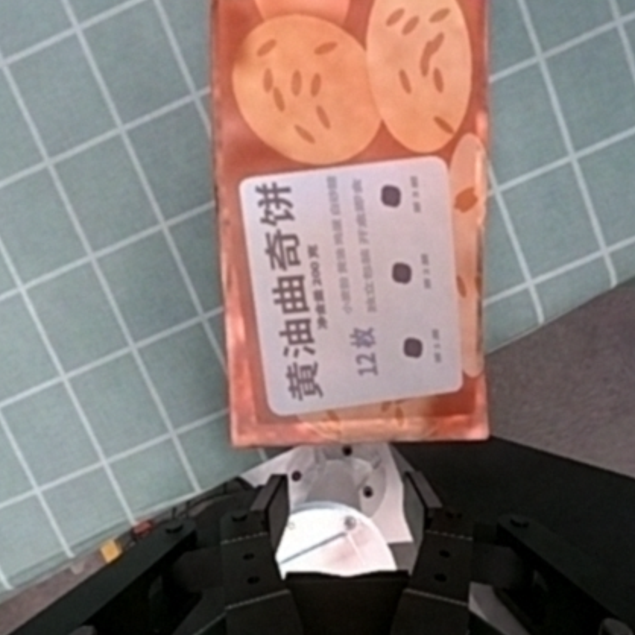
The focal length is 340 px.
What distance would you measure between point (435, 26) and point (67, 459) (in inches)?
9.24

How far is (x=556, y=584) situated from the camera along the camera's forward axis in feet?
0.195

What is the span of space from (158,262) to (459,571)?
183mm

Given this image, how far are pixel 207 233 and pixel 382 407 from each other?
12.4cm

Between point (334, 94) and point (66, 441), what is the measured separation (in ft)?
0.628

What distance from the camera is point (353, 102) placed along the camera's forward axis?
14.2 cm

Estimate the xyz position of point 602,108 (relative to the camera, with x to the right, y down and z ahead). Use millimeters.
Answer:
(136, -85, 188)

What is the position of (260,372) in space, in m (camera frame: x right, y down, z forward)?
(-0.019, 0.025, 0.122)

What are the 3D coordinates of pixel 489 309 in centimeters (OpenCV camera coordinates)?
(8.6, 0.4, 16.9)

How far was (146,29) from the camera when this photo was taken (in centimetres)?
21.5

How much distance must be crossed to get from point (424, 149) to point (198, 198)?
0.109 m

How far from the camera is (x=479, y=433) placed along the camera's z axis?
0.110m

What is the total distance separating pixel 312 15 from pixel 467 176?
7.2 cm

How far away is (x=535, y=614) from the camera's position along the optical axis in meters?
0.065

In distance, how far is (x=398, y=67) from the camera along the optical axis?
0.471ft

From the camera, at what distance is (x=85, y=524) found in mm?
159

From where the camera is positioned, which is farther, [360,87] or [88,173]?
[88,173]

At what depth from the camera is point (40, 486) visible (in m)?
0.166

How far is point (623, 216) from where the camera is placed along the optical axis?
0.175 meters
